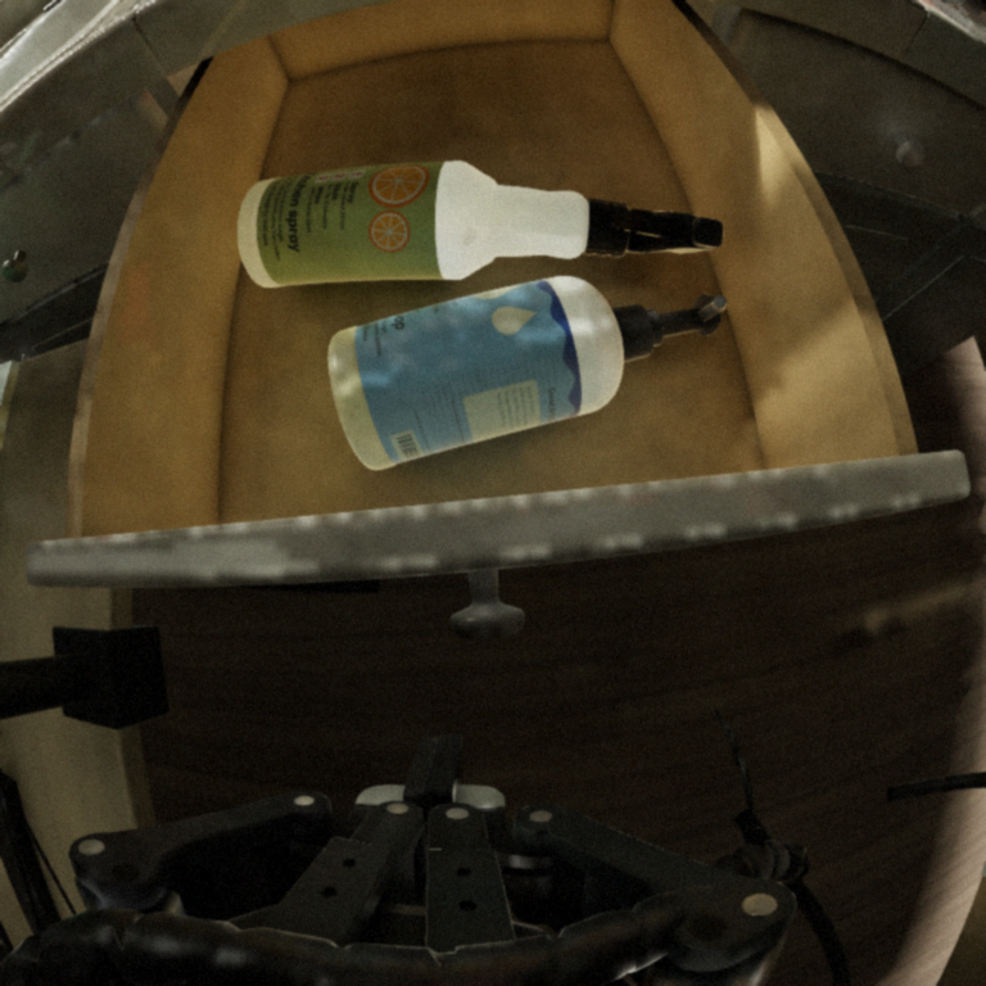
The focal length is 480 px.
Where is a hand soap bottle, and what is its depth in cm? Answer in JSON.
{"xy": [509, 333], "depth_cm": 18.4}
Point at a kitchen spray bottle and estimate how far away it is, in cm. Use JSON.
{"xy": [299, 231], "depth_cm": 20.8}
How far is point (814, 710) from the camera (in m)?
0.864
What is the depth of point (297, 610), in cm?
96.9
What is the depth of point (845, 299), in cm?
14.3
